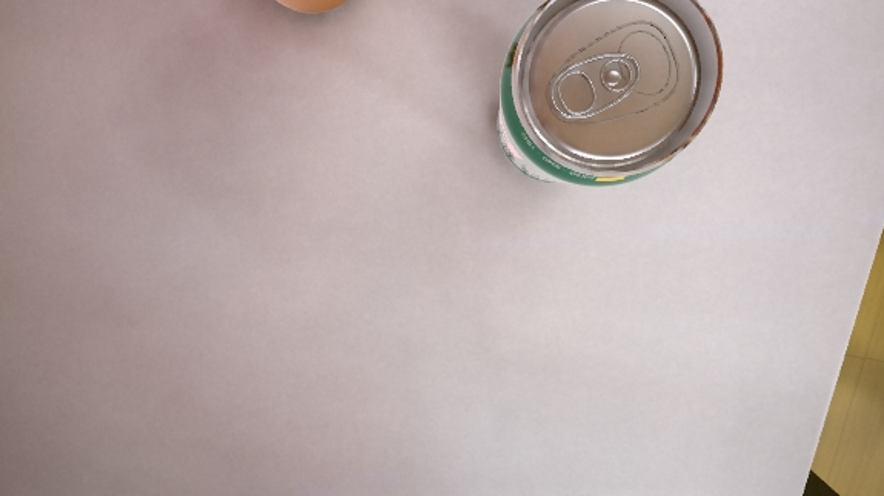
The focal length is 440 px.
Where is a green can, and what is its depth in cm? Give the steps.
Pixel: (643, 49)
Opposite edges: (503, 70), (720, 86)
Span in pixels = √((720 - 503)² + (86 - 70)²) = 218 px
Actual span ≈ 5.3 cm
Distance from the camera = focal length · actual span / span in pixels = 440 · 5.3 / 218 = 10.7 cm
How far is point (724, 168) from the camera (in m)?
0.202
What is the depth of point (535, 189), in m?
0.213
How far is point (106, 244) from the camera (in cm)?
24.4
